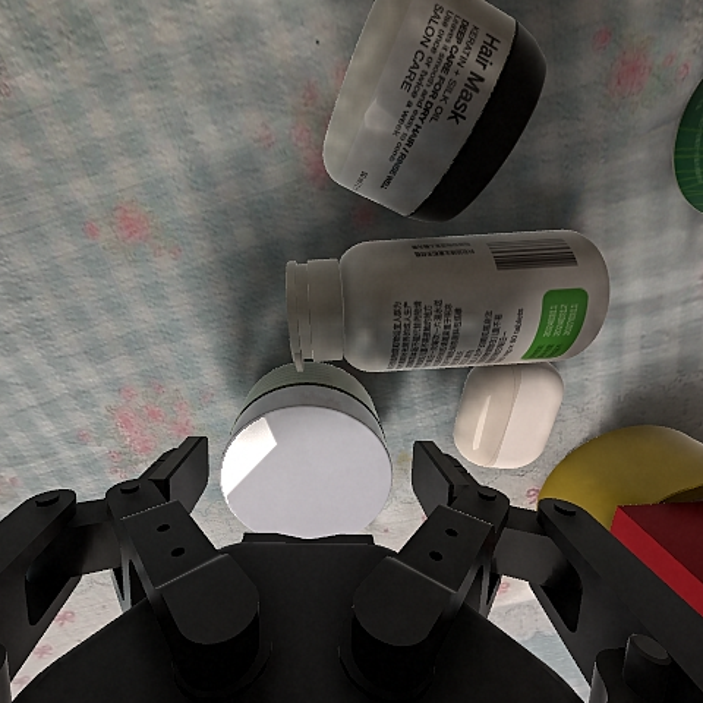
Q1. Depth estimate for the point at column 566, row 492, please. Roughly is fine.
A1. Approximately 7 in.

Q2. gripper cam: up or down to line up with the point at column 566, row 492?
A2. In the picture, down.

Q3. Is the point at column 671, row 441 left or right of the gripper, and by how much? Roughly is fine.
A3. It's 7 in right.

Q4. What's the camera's distance to the point at column 671, row 441? Roughly is fine.
A4. It's about 6 in away.

Q5. How far do I shift left or right to line up with the point at column 566, row 492? Roughly is fine.
A5. Best guess: 5 in right.

